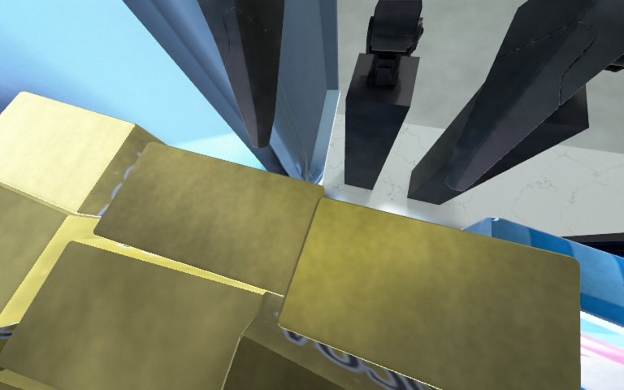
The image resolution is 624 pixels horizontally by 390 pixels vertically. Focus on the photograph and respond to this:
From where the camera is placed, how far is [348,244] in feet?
0.130

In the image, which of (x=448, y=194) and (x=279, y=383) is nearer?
(x=279, y=383)

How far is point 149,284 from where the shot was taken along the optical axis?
44 mm

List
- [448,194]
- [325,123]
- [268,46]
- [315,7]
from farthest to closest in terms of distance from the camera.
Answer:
1. [448,194]
2. [325,123]
3. [315,7]
4. [268,46]

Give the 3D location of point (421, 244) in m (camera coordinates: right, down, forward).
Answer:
(0.022, 0.010, 0.038)

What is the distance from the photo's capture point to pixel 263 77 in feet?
0.290

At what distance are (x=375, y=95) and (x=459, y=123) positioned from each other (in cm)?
28.9

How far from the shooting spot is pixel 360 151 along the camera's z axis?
63.8 cm

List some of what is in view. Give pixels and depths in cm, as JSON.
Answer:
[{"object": "yellow drink carton", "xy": [153, 213], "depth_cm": 4.8}]

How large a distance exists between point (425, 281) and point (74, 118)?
101mm

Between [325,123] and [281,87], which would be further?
[325,123]

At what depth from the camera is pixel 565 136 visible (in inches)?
14.71

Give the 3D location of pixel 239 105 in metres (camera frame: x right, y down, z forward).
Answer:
(-0.032, -0.040, 0.086)

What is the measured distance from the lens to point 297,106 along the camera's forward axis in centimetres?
42.9

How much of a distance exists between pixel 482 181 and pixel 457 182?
0.706 m

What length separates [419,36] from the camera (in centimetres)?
32.4

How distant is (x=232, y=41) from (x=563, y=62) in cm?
10.1

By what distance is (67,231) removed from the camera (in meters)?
0.049
